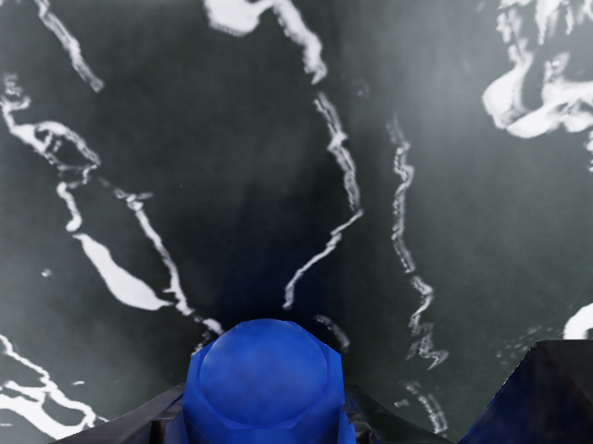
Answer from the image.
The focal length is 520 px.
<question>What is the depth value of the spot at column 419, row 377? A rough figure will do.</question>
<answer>about 0.15 m</answer>
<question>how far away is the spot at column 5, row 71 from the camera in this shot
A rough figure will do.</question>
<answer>about 0.10 m</answer>
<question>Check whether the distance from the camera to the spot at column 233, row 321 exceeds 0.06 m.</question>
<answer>yep</answer>
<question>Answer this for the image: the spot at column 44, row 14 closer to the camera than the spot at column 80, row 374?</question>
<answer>yep</answer>
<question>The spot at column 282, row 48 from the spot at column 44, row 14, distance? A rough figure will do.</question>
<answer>about 0.05 m</answer>
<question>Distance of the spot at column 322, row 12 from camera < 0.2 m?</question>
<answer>yep</answer>
